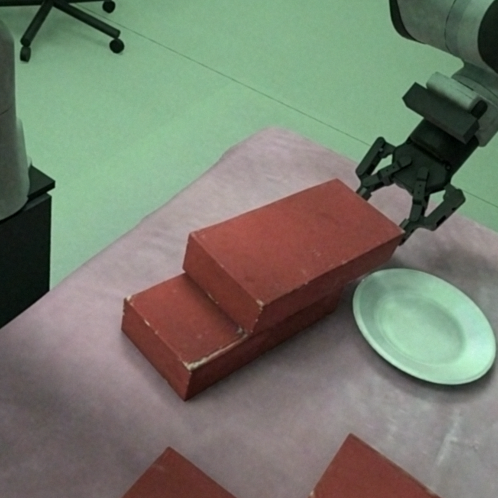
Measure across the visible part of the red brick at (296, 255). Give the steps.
Physical size ≈ 12.5 cm
Edge pixels: (268, 204), (320, 298)
Size in the image = sqrt((320 - 268)^2 + (298 - 204)^2) = 107 px
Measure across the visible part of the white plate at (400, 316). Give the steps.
Physical size ≈ 17.7 cm
Edge pixels: (355, 291), (493, 360)
Size in the image = sqrt((493 - 355)^2 + (360 - 291)^2) = 154 px
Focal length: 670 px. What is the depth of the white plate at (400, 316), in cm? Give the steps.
Depth = focal length * physical size / size in the image = 670 * 17.7 / 154 = 77.0 cm
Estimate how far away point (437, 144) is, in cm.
81.7
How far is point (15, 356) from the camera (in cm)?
69.3
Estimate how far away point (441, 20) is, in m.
0.776
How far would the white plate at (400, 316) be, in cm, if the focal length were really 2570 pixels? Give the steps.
Depth = focal length * physical size / size in the image = 2570 * 17.7 / 154 = 295.4 cm
